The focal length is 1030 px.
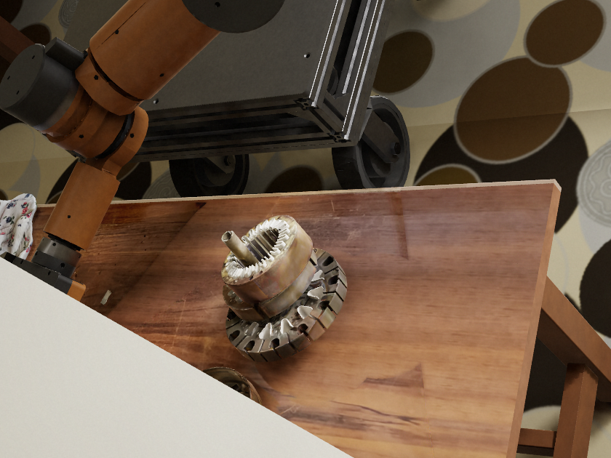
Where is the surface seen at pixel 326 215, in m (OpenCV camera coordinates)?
(0.024, -0.015, 1.135)

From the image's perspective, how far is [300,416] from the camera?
3.386 feet

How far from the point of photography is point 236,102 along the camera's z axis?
1397 mm

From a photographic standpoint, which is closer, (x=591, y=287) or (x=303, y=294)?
(x=303, y=294)

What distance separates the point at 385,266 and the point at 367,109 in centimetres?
53.8

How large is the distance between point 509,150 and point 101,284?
0.69 meters

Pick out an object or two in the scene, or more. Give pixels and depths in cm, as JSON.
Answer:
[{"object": "stator", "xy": [266, 285], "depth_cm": 100.6}]

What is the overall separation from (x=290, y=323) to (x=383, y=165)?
636mm

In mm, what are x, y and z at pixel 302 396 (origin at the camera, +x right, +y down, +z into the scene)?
(-3, 169, 1041)

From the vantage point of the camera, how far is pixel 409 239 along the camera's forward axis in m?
1.06

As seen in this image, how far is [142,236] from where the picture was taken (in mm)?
1286

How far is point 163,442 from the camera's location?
1.836 ft

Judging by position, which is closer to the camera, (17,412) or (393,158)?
(17,412)

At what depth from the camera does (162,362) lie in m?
0.56

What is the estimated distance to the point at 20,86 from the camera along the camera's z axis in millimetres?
1044

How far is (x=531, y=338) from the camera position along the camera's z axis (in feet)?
3.09

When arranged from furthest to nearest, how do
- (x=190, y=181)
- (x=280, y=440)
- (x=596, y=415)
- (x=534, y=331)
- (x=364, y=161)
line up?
(x=190, y=181), (x=364, y=161), (x=596, y=415), (x=534, y=331), (x=280, y=440)

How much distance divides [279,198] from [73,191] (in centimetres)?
23.2
